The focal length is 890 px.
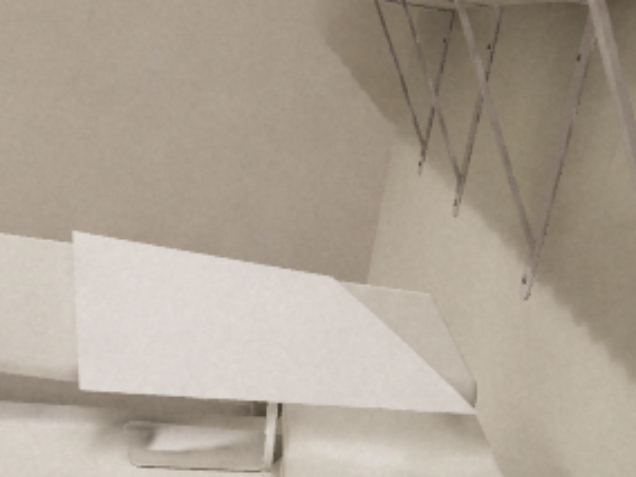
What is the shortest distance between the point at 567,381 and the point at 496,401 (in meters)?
0.207

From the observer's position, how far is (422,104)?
1.833 m

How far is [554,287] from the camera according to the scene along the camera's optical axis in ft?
2.788

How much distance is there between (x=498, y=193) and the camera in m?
1.118

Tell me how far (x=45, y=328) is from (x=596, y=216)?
0.497m

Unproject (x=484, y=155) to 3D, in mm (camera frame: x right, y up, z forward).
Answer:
(223, 107, 1223)

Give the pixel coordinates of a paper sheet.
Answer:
[305, 348]

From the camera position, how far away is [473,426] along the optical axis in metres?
0.469

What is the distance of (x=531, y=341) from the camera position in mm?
885

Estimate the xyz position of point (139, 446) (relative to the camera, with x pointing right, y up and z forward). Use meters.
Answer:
(-0.084, -0.098, 0.408)

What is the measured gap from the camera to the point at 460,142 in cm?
139.9

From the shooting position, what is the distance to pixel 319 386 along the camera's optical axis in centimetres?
44.2

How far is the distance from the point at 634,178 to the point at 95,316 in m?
0.309

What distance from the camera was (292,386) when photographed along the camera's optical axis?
437 mm

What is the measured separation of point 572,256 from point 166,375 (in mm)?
498
